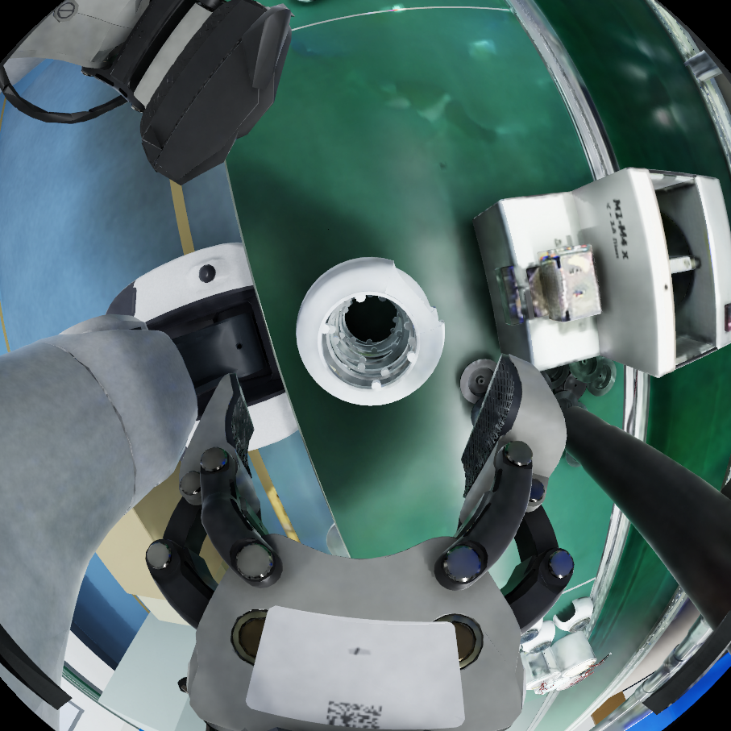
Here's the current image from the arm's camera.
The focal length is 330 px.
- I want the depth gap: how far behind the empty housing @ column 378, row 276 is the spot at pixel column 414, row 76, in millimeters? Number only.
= 83
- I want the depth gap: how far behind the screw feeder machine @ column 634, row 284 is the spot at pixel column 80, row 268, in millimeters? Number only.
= 944
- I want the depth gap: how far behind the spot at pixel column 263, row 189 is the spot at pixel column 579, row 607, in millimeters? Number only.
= 99
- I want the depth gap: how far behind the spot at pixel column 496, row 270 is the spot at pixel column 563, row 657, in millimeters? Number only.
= 149
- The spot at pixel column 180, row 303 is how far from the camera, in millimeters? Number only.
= 758
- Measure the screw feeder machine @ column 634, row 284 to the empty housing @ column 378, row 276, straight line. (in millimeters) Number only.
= 154
